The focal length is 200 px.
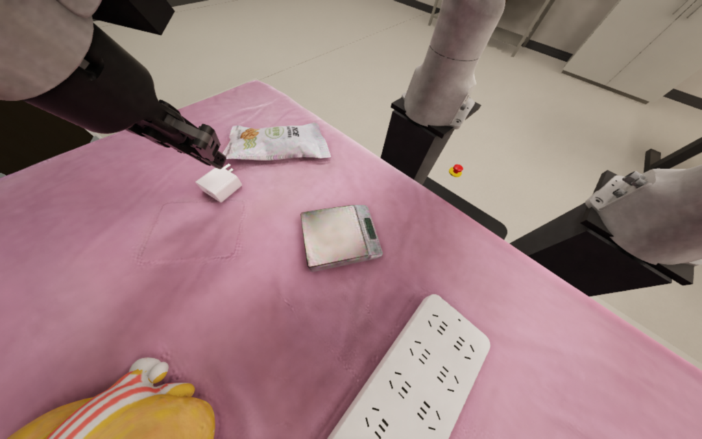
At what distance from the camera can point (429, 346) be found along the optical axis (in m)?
0.254

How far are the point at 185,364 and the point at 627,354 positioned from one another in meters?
0.604

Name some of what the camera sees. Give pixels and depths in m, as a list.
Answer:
- white power strip [417,389]: 0.232 m
- white power adapter [222,178]: 0.363 m
- digital kitchen scale [330,233]: 0.334 m
- white snack bag [304,143]: 0.426 m

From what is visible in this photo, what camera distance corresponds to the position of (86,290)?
0.933ft

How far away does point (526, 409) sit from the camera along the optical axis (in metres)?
0.253

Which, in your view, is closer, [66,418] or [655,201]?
[66,418]

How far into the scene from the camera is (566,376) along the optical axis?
0.899 ft

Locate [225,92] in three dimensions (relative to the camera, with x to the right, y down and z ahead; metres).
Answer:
(-0.334, -0.340, 0.543)

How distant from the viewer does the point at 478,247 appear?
362 millimetres

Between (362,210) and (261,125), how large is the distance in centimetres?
33.5

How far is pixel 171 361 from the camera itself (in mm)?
252

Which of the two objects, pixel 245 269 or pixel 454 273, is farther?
pixel 454 273

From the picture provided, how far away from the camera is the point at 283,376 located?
25.2cm

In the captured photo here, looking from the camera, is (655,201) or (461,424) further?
(655,201)

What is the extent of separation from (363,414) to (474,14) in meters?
0.615

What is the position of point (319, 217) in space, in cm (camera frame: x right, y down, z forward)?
(-5.4, -0.3, 34.7)

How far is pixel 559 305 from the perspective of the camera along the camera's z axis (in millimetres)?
321

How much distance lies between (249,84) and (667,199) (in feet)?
2.964
